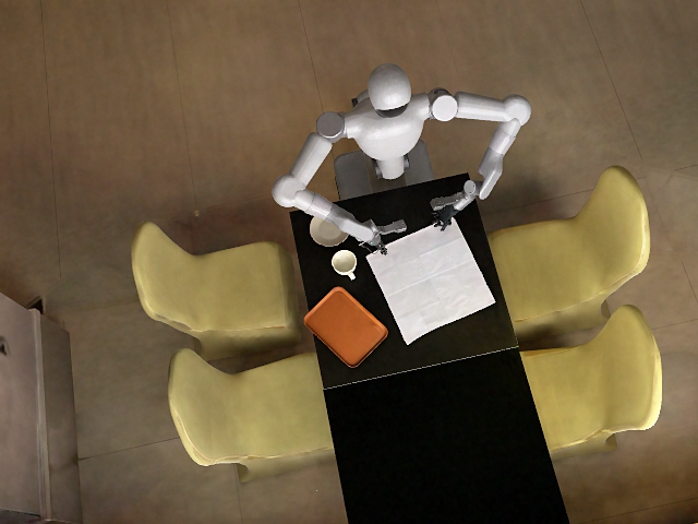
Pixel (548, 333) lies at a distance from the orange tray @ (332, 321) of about one hundred fourteen centimetres.
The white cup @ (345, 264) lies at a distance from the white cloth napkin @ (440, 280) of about forty centimetres.
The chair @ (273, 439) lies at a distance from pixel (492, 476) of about ninety-six centimetres.
